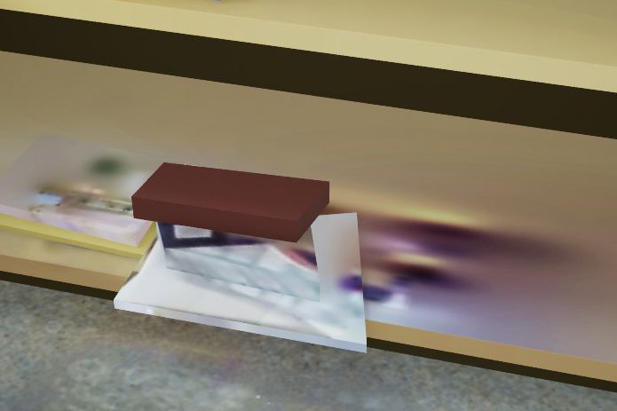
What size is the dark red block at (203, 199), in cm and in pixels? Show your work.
Actual span ~ 18.9 cm
Endpoints: (136, 191), (320, 213)
Span in the image = sqrt((320 - 136)**2 + (213 - 191)**2) = 185 px
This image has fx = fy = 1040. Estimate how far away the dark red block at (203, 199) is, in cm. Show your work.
Distance = focal length * actual span / span in the image = 1040 * 18.9 / 185 = 106.2 cm
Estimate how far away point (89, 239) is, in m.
1.087
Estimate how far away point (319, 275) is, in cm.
104.4
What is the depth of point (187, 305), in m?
1.003
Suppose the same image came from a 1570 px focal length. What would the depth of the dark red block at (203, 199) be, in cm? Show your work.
Distance = focal length * actual span / span in the image = 1570 * 18.9 / 185 = 160.4 cm
